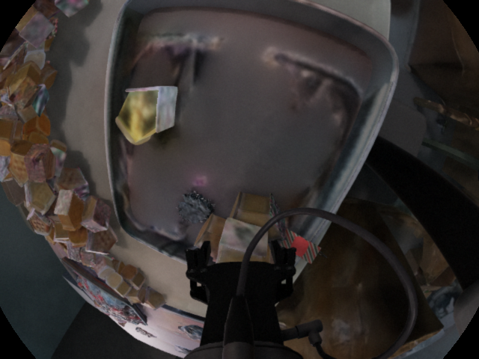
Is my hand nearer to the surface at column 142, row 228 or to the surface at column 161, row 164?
surface at column 161, row 164
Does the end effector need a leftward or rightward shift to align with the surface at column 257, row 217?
right
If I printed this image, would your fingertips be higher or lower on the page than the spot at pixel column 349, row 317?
higher
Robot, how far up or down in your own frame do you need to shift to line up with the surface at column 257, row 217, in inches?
1.2 up
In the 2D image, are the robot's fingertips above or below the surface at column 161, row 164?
below
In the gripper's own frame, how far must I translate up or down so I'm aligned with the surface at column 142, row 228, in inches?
1.3 down
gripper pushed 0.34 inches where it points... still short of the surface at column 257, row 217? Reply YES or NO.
YES
